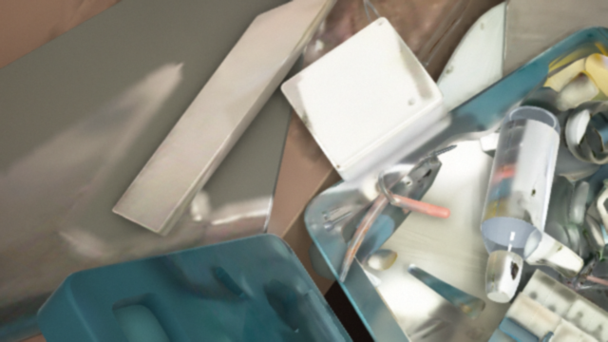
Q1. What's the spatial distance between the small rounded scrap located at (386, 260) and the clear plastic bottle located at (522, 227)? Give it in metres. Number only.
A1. 0.134

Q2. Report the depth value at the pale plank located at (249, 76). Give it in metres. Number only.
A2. 1.090

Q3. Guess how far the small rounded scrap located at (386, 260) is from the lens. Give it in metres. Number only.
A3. 1.045

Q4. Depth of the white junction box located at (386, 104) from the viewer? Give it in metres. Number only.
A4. 1.023

